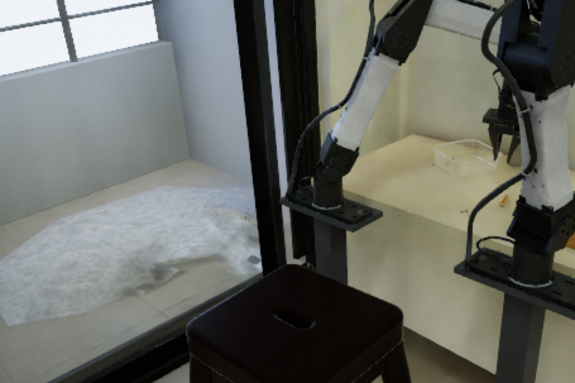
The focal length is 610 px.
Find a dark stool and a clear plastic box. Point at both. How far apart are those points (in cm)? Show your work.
Dark stool: at (287, 367), depth ~ 90.6 cm
Clear plastic box: at (473, 154), depth ~ 154.2 cm
Offset in the image plane ~ 63.3 cm
Depth offset = 154.2 - 90.6 = 63.6 cm
Straight-line distance = sqrt(offset in the image plane**2 + depth offset**2) = sqrt(63.3**2 + 63.6**2) = 89.7 cm
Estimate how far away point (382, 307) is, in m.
1.016
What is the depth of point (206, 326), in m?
1.014
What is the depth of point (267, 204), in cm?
166.3
